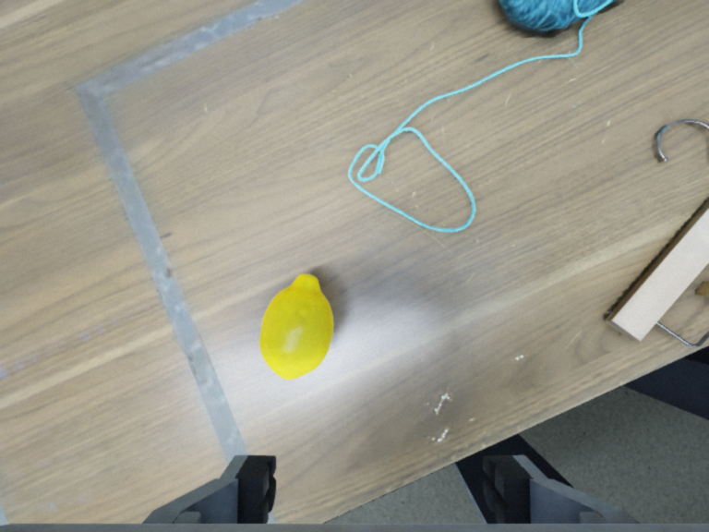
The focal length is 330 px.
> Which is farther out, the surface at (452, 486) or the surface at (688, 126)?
The surface at (452, 486)
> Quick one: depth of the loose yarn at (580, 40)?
About 30.9 centimeters
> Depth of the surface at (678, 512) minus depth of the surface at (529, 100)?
About 81.6 centimeters
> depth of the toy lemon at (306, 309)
About 25.0 centimeters
